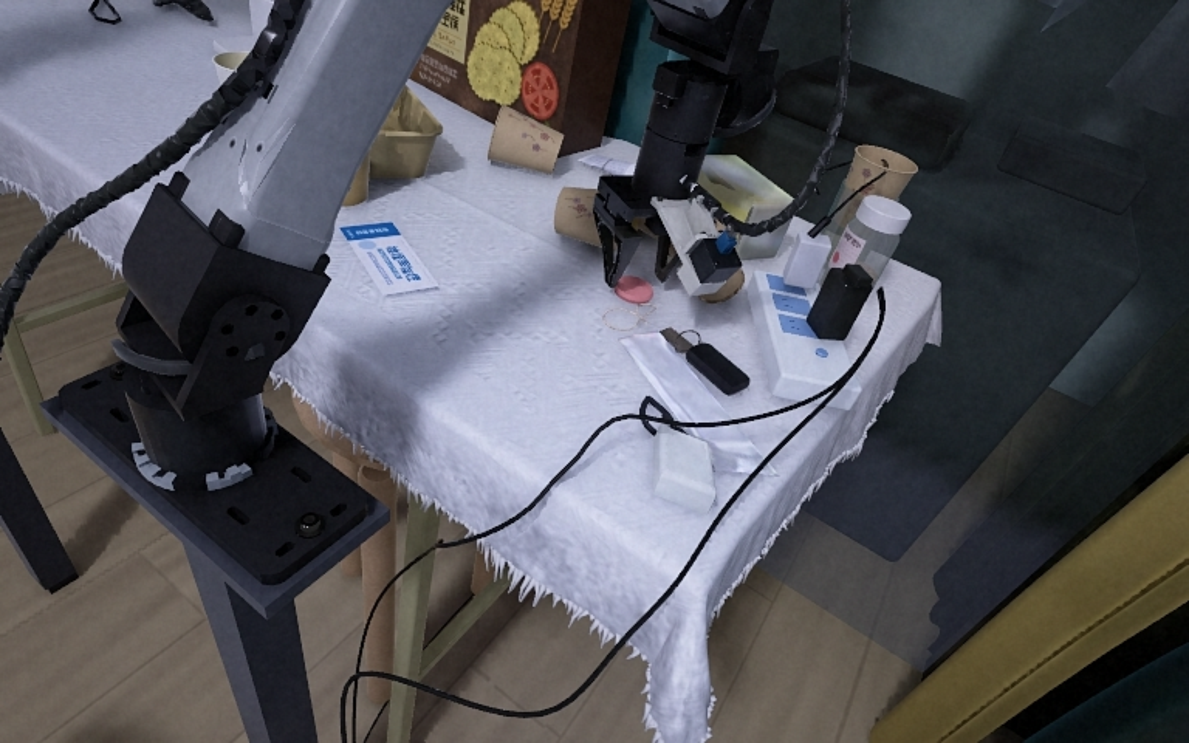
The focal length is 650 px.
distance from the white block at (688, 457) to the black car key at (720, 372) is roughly 125 millimetres
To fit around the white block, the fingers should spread 50 millimetres.
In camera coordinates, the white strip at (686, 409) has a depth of 541 millimetres.
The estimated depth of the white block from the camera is 470 millimetres.
